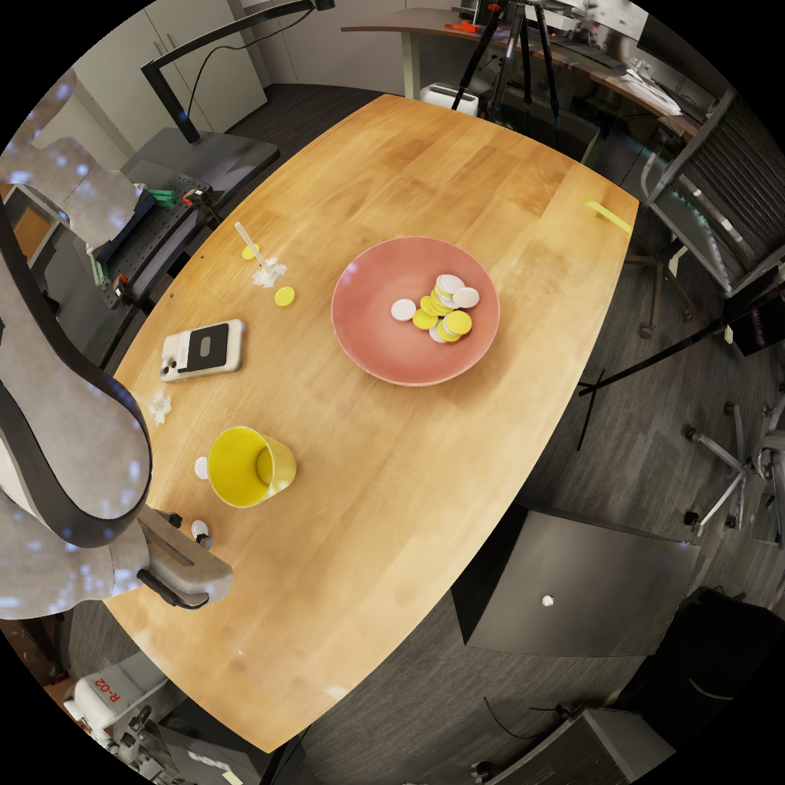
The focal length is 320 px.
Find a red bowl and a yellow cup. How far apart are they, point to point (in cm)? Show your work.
Red bowl: pixel (382, 334), depth ≈ 36.2 cm
Yellow cup: pixel (246, 458), depth ≈ 32.5 cm
Difference across the image ≈ 20.8 cm
Depth difference = 36.2 - 32.5 = 3.7 cm
Total distance = sqrt(difference across the image^2 + depth difference^2) = sqrt(20.8^2 + 3.7^2) = 21.1 cm
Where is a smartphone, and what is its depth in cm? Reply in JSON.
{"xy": [195, 359], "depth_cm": 36.5}
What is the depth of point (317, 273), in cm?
39.2
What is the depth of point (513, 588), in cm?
50.8
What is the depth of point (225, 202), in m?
0.459
